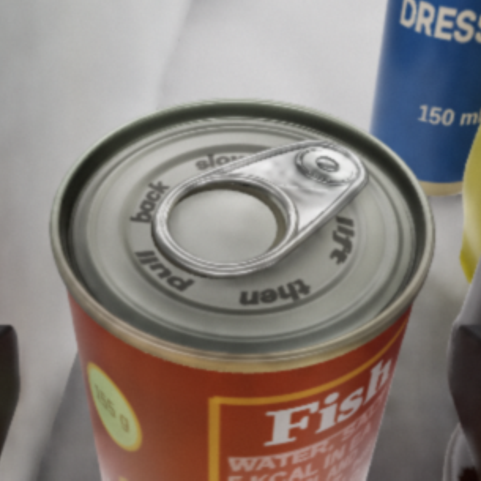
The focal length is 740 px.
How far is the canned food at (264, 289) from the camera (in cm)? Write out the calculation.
Physical size ≈ 4.5 cm
Endpoints: (66, 289), (420, 289)
Apparent size = 420 − 66 = 354 px
Depth = focal length × physical size ÷ apparent size = 740 × 4.5 ÷ 354 = 9.4 cm
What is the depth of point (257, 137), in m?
0.12
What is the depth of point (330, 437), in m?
0.10
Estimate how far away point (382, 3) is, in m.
0.37
